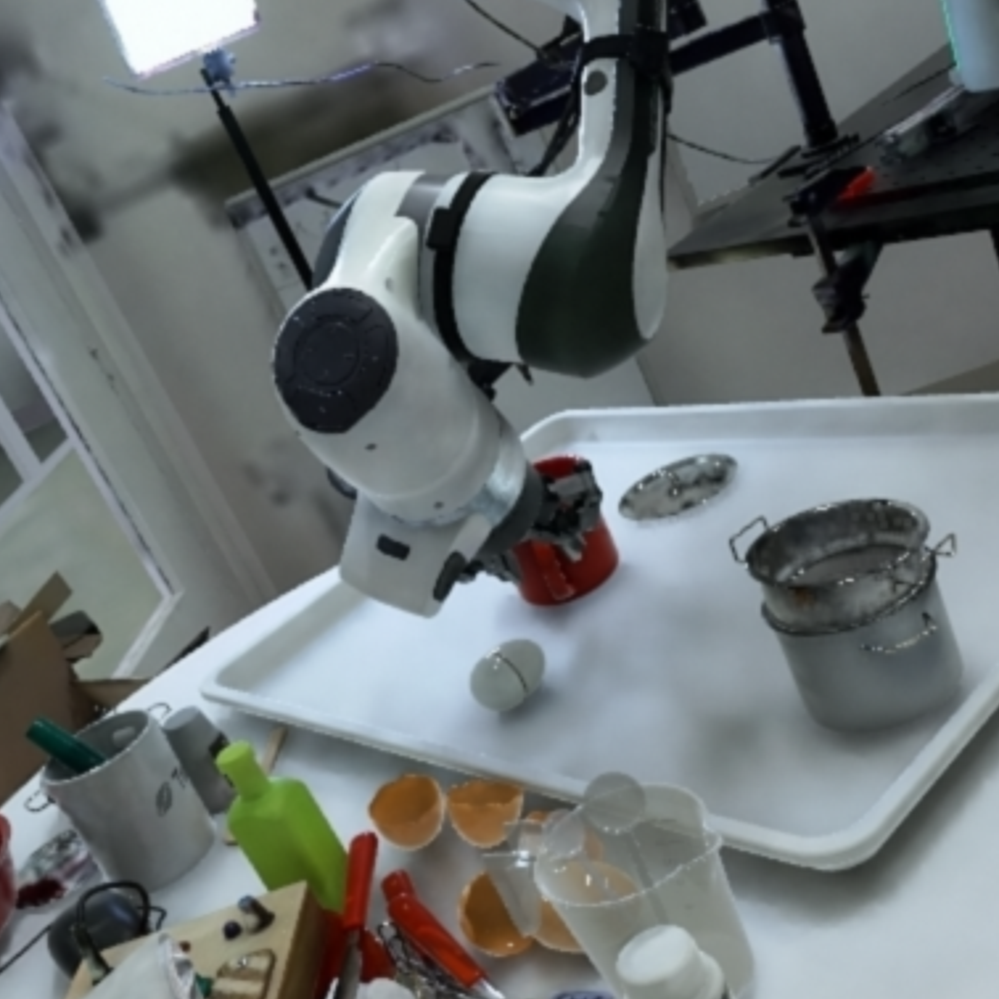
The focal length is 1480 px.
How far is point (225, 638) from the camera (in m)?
1.34
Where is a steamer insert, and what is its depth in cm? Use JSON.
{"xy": [849, 543], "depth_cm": 83.6}
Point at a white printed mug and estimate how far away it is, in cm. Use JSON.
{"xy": [125, 839], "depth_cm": 96.9}
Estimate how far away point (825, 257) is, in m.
1.22
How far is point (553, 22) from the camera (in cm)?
253.4
